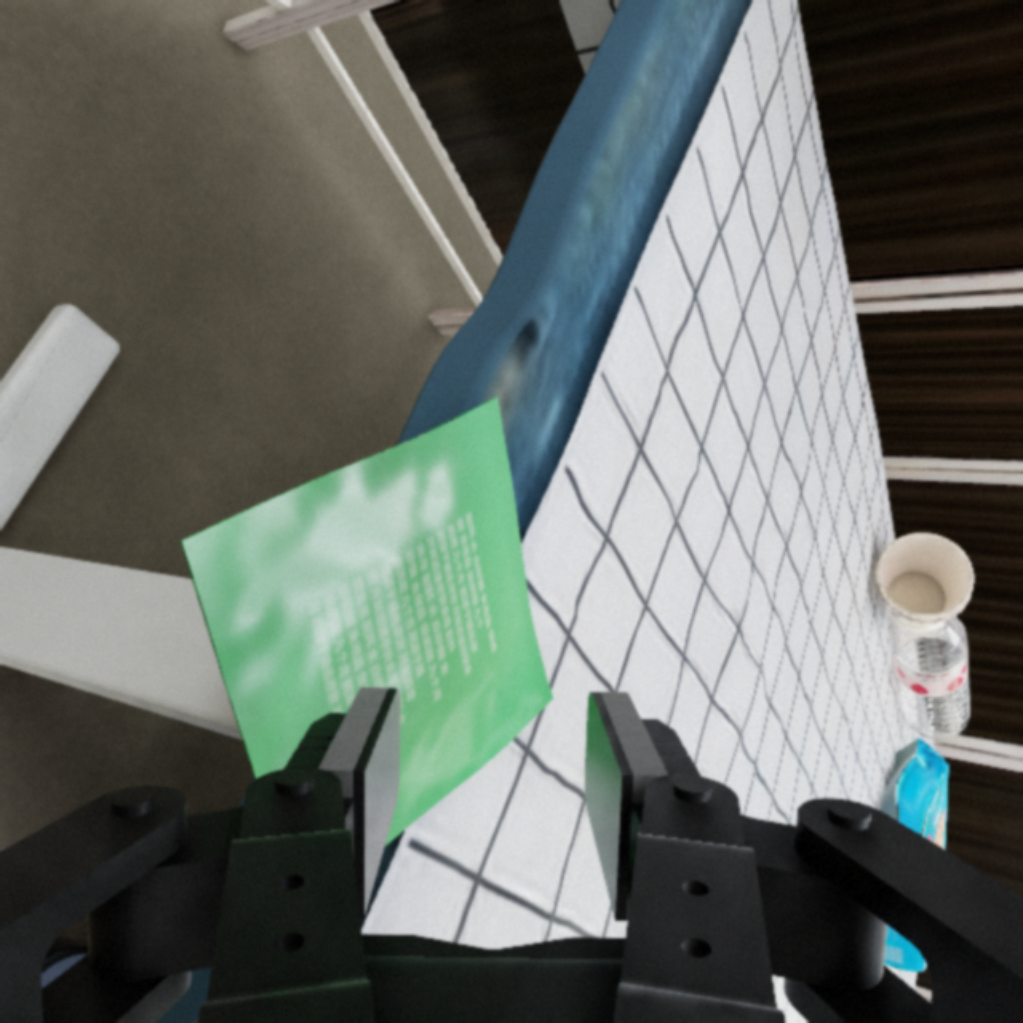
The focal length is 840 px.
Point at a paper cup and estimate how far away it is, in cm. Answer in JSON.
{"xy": [932, 558], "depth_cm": 71.2}
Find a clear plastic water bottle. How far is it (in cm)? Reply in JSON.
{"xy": [929, 657], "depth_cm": 78.1}
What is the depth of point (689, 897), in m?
0.079
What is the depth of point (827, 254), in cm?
50.1
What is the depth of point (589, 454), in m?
0.266
